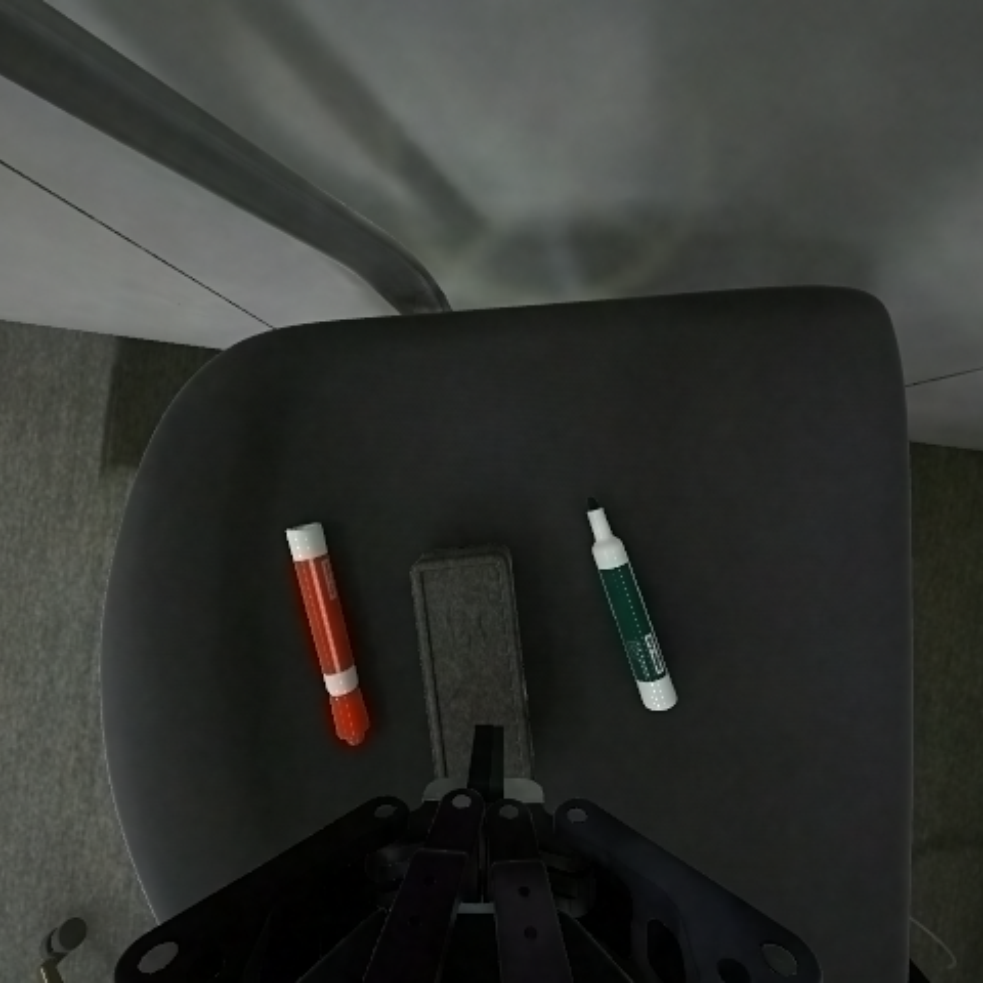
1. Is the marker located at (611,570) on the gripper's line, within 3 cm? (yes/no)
no
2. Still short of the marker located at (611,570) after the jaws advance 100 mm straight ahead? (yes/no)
no
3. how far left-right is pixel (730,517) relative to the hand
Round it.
right 0.13 m
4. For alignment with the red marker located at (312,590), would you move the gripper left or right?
left
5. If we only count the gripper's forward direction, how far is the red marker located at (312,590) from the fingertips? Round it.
0.08 m
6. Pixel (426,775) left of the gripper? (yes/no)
yes
